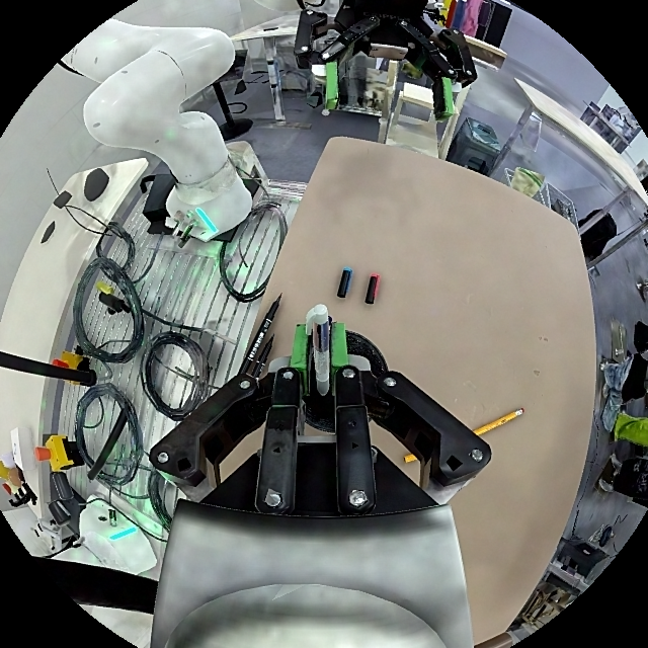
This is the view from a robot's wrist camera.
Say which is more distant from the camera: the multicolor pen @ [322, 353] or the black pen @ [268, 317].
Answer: The black pen
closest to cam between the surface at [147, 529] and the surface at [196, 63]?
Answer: The surface at [196, 63]
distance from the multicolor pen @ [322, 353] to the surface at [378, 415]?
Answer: 0.058 metres
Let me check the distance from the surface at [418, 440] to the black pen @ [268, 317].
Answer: 0.235 metres
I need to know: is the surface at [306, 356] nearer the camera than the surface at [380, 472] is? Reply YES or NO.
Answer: NO
